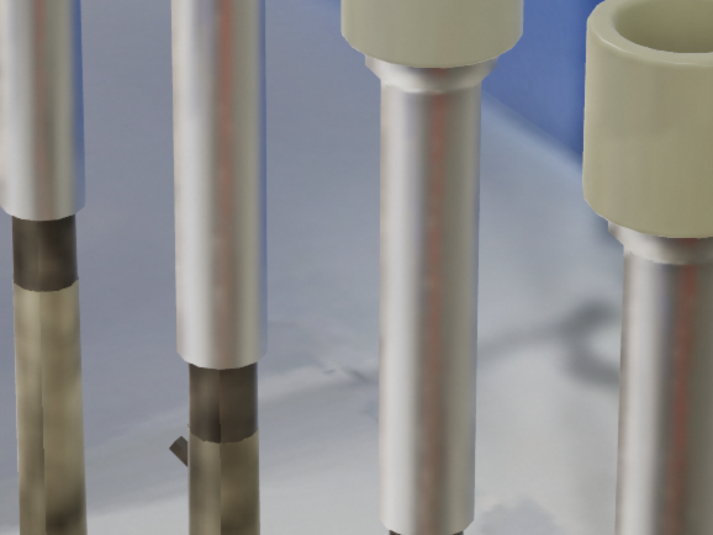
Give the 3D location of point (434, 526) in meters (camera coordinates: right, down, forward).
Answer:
(0.010, 0.032, 0.557)

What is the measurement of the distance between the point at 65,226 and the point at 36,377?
2.4 centimetres

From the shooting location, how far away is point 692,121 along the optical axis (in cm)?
47.9

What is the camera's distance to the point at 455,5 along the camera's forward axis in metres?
0.521

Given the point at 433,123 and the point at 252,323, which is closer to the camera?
the point at 433,123

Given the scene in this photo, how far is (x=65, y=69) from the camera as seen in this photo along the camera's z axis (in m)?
0.627

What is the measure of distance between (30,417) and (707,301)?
0.180m

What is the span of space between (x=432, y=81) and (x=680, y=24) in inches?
1.71

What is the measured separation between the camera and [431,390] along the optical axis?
0.549 m

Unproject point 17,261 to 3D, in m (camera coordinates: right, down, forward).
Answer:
(-0.048, -0.001, 0.642)

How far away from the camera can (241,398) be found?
0.601 metres

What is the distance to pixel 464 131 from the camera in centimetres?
53.4

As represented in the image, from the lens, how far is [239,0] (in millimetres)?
573

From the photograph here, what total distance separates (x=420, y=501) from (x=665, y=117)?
0.092 m

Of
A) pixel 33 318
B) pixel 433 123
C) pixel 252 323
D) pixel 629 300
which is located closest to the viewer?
pixel 629 300

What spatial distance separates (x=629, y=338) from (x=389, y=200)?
0.050 meters

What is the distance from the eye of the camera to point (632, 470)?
19.91 inches

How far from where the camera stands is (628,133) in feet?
1.581

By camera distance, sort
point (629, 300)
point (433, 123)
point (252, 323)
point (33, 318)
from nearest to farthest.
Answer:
point (629, 300) < point (433, 123) < point (252, 323) < point (33, 318)

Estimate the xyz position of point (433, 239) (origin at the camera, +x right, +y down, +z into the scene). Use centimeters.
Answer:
(0.9, -0.3, 53.9)

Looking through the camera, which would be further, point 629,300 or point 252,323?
point 252,323

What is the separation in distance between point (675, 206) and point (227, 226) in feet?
0.380
